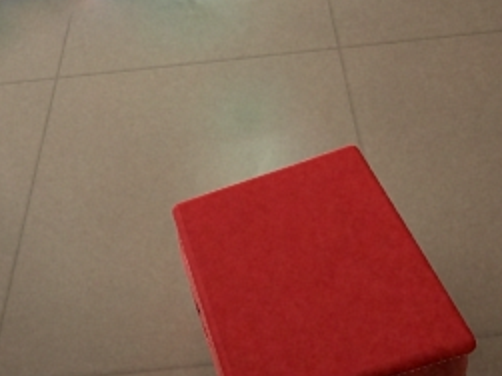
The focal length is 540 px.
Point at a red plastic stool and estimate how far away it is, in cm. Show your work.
Location: (285, 317)
Edge pixels: (210, 354), (442, 284)
Apparent size = sqrt((442 - 210)^2 + (354 - 284)^2) = 242 px
True size ≈ 28.0 cm
Distance from the camera = focal length * true size / apparent size = 540 * 28.0 / 242 = 62.5 cm
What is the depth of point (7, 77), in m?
1.529
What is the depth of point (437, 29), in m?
1.526
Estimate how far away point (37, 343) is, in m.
1.069
